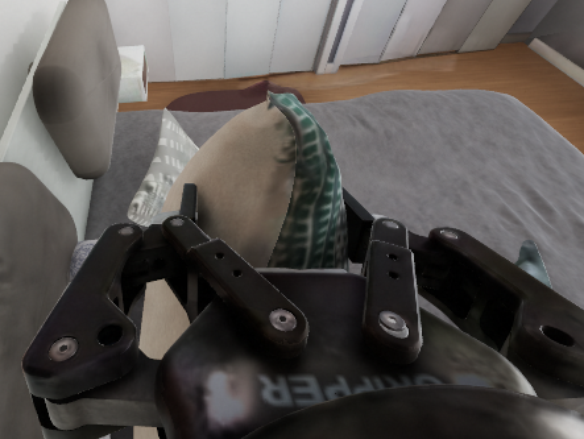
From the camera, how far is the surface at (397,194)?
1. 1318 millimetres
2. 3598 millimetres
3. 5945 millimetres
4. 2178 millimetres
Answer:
1. 1318 millimetres
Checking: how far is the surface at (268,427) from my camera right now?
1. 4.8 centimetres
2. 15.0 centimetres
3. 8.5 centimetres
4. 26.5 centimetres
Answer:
1. 4.8 centimetres
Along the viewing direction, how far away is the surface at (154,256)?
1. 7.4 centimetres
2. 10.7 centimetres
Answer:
2. 10.7 centimetres
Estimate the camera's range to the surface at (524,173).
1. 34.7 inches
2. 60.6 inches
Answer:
2. 60.6 inches
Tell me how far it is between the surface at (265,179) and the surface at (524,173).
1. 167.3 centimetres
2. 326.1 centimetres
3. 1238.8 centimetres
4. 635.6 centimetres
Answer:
1. 167.3 centimetres
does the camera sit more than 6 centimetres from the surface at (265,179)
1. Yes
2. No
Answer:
1. Yes
